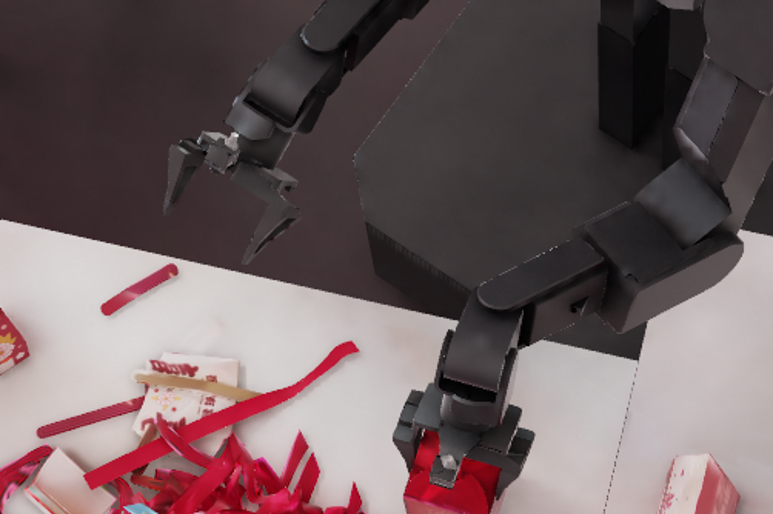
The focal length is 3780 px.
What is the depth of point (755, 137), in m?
3.84
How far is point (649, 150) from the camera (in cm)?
468.3
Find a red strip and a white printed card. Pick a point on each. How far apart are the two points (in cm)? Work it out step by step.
Red strip: at (216, 422), depth ~ 406.4 cm
White printed card: at (202, 405), depth ~ 407.5 cm
Gap in the image plane ~ 2.4 cm
Depth gap = 407.5 - 406.4 = 1.1 cm
Distance = sqrt(gap in the image plane**2 + depth gap**2) = sqrt(2.4**2 + 1.1**2) = 2.6 cm
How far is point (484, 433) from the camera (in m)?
3.87
